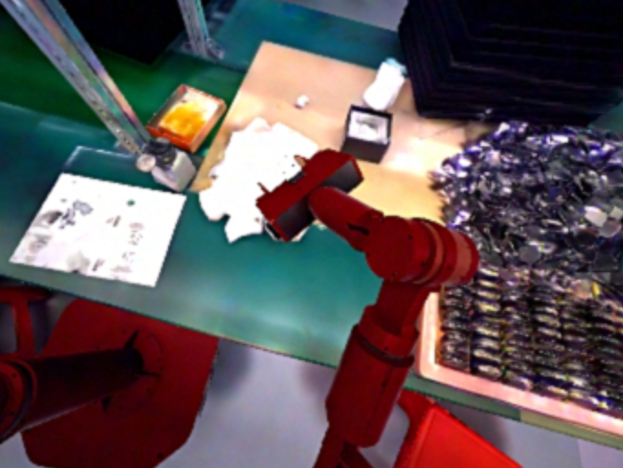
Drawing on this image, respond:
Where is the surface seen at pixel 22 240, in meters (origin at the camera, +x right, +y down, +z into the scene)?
(-0.559, 0.006, 0.519)

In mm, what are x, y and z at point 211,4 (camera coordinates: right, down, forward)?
(-319, -728, 784)

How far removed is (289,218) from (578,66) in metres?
0.761

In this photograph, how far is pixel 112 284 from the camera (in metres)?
0.516

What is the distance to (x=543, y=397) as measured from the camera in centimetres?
51.3

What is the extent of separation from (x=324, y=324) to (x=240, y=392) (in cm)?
86.2

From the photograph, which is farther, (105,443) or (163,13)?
(105,443)

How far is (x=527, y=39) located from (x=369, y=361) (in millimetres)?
689

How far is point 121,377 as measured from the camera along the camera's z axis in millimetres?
829

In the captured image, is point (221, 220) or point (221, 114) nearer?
point (221, 220)

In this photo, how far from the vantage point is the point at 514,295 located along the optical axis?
0.551m

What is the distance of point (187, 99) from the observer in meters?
0.662

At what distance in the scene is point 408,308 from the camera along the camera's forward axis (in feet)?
0.859

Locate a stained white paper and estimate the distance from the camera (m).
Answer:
[139,244], 0.541 m

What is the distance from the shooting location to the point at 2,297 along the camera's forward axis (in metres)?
1.009

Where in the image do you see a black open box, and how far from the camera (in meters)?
[360,136], 0.608 meters

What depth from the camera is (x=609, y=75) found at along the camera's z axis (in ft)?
2.005

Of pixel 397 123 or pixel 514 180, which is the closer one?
pixel 514 180

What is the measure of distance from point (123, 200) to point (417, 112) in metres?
0.756
